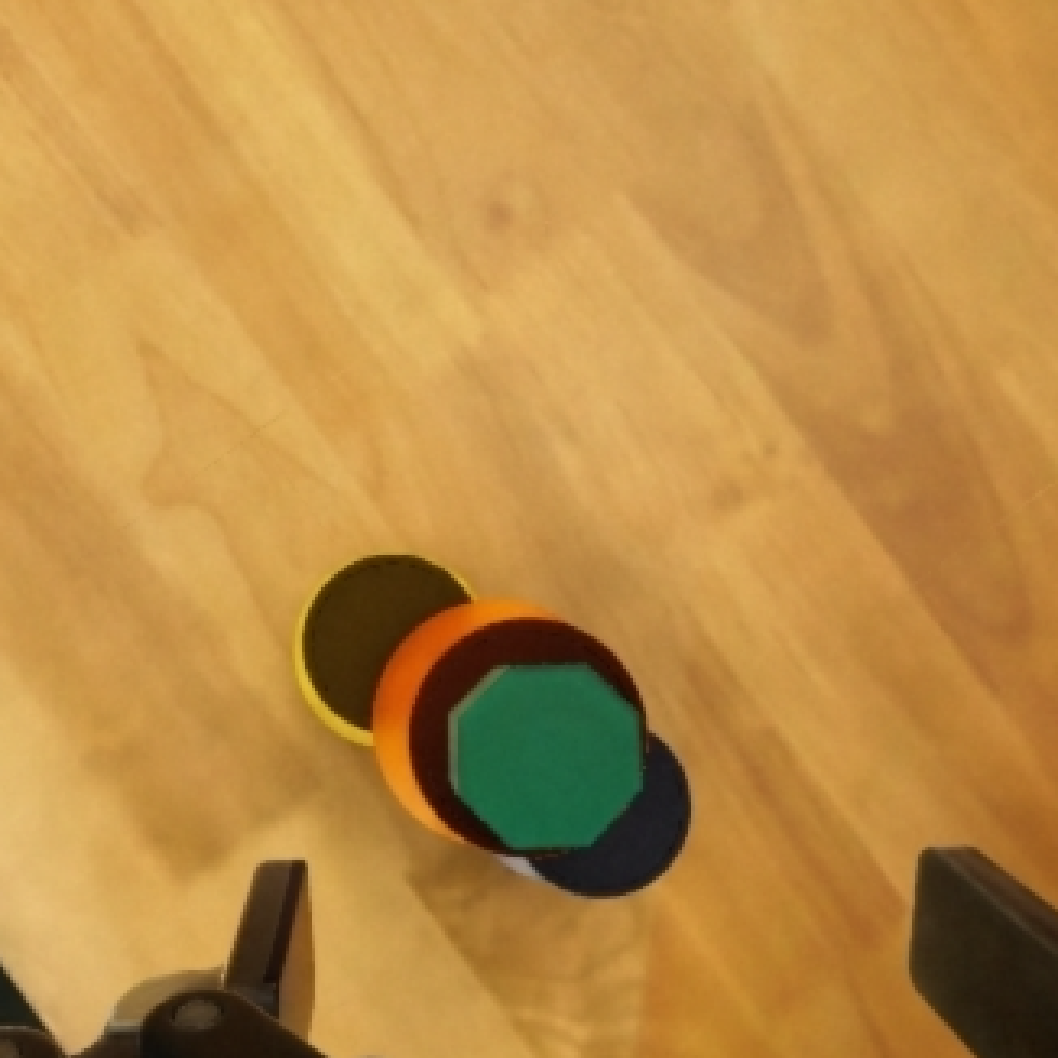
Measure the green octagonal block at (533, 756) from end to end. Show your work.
Actual size ≈ 4.0 cm
Endpoints: (447, 760), (642, 752)
Size in the image = √((642 - 447)² + (760 - 752)²) = 195 px
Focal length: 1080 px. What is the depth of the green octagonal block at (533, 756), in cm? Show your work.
Distance from the camera = focal length × actual size / size in the image = 1080 × 4.0 / 195 = 22.2 cm
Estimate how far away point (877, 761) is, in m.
0.43
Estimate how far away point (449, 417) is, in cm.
42.8
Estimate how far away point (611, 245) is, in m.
0.43
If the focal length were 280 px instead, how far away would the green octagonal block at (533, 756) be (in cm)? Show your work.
Distance from the camera = focal length × actual size / size in the image = 280 × 4.0 / 195 = 5.7 cm
